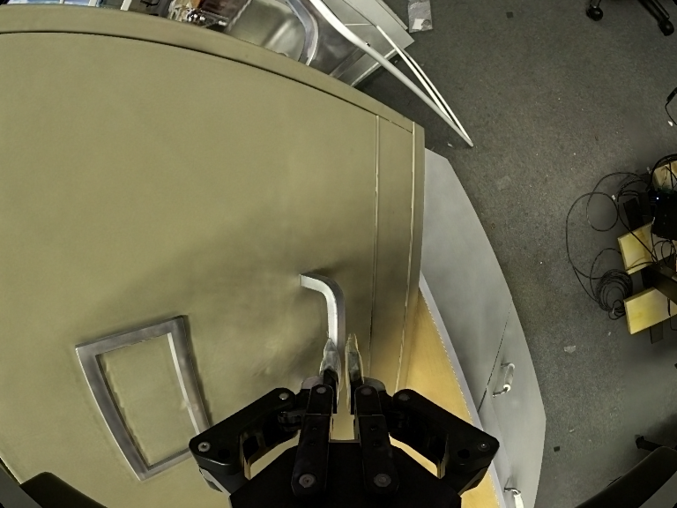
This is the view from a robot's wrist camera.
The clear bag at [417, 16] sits 107.4 centimeters from the camera.
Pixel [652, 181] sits 57.0 centimeters from the camera.
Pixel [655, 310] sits 58.8 centimeters from the camera.
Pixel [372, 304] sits 27.9 centimeters from the camera.
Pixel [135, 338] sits 10.2 centimeters from the camera.
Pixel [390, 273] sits 30.0 centimeters from the camera.
